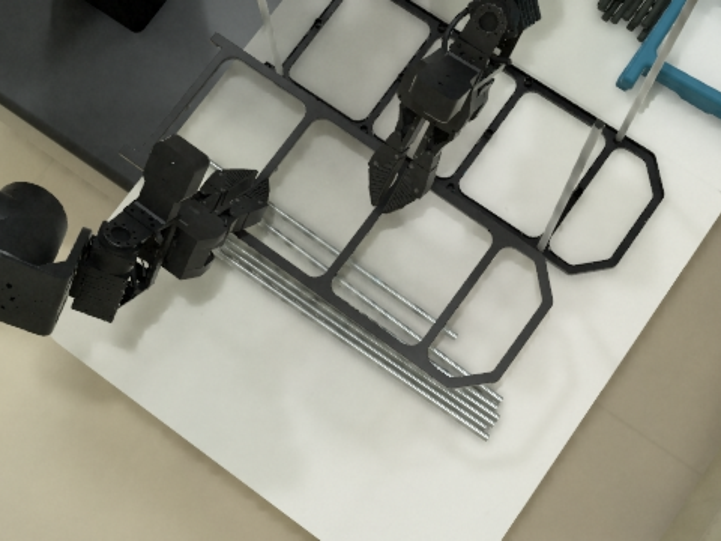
Measured from the camera, the silver metal rod at pixel (409, 376) is 1.3m away.
Measured from the camera, the spot at (331, 2) is 1.4m away.
Measured from the camera, the spot at (460, 359) is 1.3m away.
Measured from the camera, the spot at (624, 445) is 1.9m away.
Measured from the camera, the spot at (705, 374) is 1.9m away.
